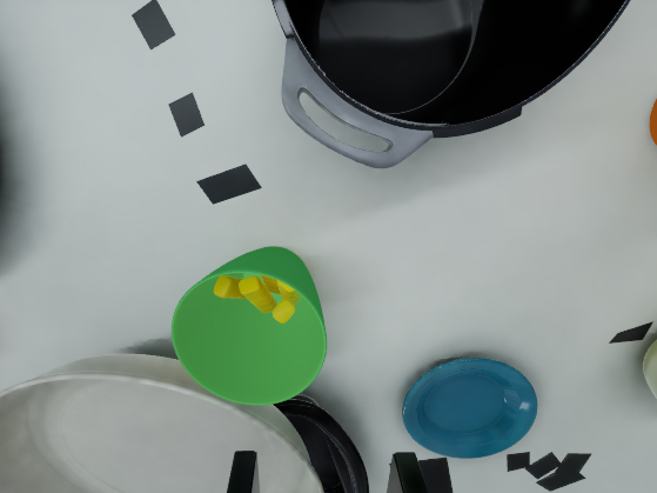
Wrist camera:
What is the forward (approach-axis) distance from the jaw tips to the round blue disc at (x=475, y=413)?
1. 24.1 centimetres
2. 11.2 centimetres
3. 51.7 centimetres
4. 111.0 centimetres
2. 11.2 centimetres
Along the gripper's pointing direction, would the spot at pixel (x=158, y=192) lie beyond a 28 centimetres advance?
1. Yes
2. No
2. No
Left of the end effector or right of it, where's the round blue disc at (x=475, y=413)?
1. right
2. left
1. right
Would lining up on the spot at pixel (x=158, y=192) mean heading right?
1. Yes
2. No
2. No
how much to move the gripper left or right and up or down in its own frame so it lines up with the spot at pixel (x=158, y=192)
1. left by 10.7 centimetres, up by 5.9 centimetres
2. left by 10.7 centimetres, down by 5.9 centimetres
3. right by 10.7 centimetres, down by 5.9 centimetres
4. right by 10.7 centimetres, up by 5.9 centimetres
1. left by 10.7 centimetres, up by 5.9 centimetres
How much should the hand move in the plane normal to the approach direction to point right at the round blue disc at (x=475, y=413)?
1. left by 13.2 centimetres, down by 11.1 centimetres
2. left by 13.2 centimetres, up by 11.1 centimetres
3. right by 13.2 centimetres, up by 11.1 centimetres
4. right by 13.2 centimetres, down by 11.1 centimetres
4. right by 13.2 centimetres, down by 11.1 centimetres
